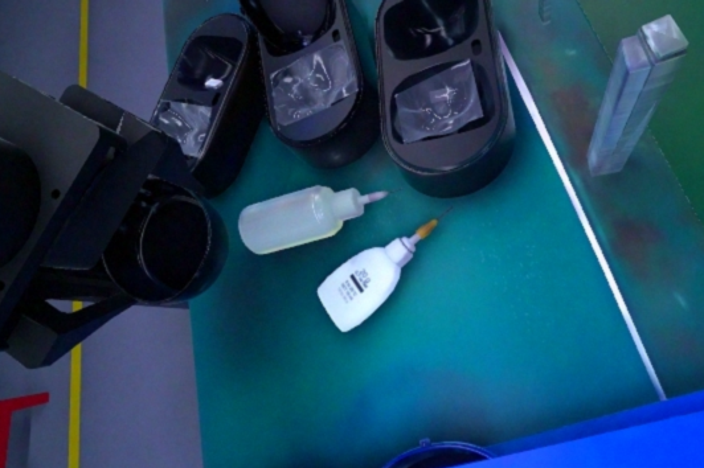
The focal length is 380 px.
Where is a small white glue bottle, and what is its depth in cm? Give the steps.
Position in the image: (359, 299)
Endpoints: (328, 313), (390, 260)
Span in pixels = sqrt((390 - 328)^2 + (313 - 260)^2) = 82 px
Actual span: about 6.1 cm
Depth = focal length * actual span / span in pixels = 380 * 6.1 / 82 = 28.3 cm
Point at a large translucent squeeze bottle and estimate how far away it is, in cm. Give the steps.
Position in the image: (307, 205)
Endpoints: (282, 195), (296, 245)
Span in pixels = sqrt((296 - 282)^2 + (245 - 195)^2) = 52 px
Actual span: about 4.0 cm
Depth = focal length * actual span / span in pixels = 380 * 4.0 / 52 = 29.2 cm
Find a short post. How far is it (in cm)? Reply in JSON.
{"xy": [637, 86], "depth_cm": 16.3}
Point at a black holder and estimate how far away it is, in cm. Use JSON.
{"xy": [312, 118], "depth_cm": 29.4}
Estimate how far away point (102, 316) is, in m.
0.20
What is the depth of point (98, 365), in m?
1.39
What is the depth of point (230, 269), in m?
0.34
